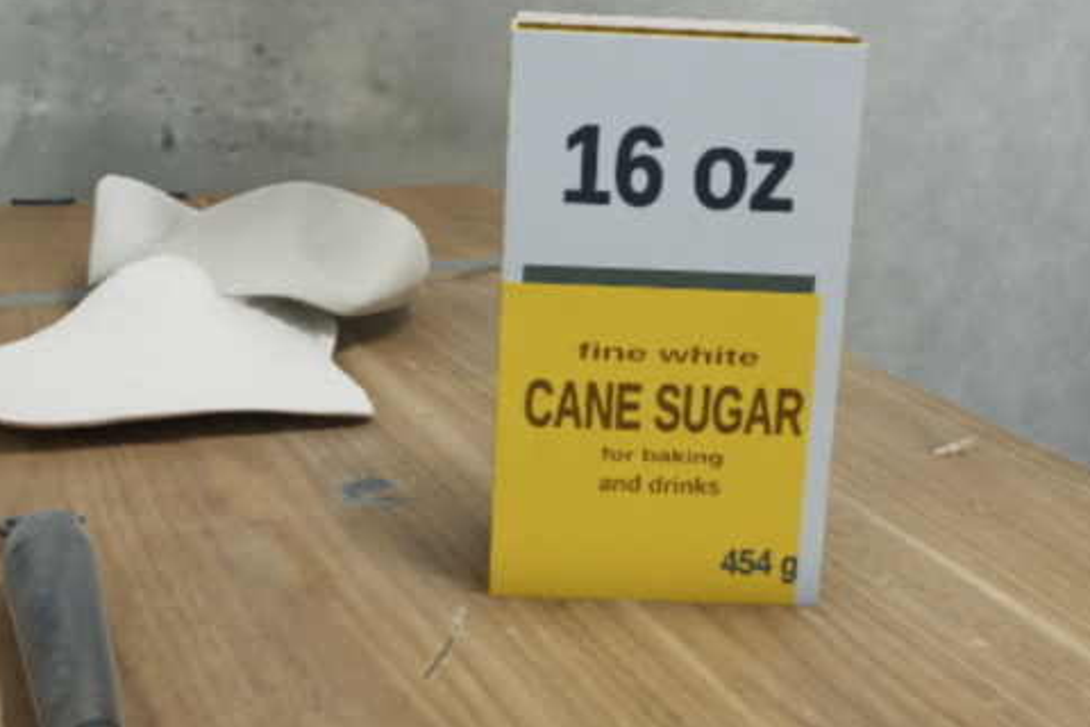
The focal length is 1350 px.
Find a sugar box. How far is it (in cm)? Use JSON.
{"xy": [732, 253], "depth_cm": 37.2}
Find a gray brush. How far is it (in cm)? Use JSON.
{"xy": [64, 646], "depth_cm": 30.3}
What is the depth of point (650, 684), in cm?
34.8
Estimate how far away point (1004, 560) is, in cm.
42.9
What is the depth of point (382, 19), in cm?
95.5
